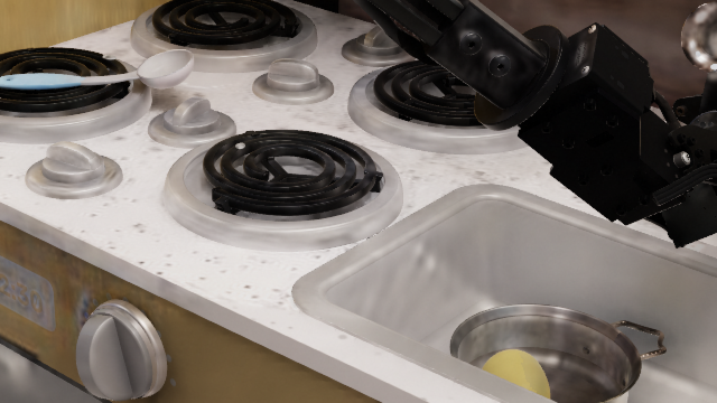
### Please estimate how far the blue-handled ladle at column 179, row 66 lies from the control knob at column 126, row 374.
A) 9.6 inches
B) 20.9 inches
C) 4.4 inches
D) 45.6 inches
A

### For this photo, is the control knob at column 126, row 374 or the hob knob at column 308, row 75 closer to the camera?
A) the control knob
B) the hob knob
A

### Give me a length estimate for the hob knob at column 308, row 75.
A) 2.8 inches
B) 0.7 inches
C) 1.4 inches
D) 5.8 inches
C

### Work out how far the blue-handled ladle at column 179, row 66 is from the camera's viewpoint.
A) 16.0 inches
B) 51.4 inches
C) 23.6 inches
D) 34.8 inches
D

